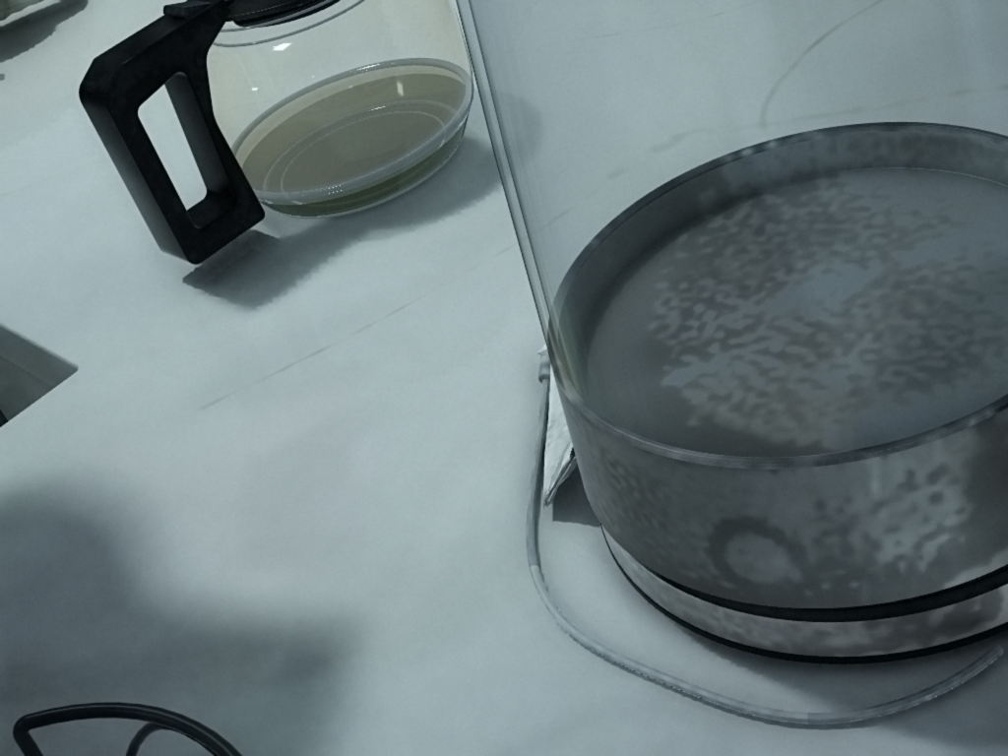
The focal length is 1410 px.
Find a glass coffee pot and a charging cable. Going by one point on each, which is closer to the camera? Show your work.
Glass coffee pot: at (340, 72), depth ≈ 58.5 cm
Charging cable: at (878, 709), depth ≈ 34.5 cm
Comparison: 34.5 < 58.5
Closer to the camera: charging cable
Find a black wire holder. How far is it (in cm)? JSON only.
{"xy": [82, 711], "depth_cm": 30.6}
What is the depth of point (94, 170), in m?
0.764
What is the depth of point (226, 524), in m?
0.484
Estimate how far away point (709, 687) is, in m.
0.369
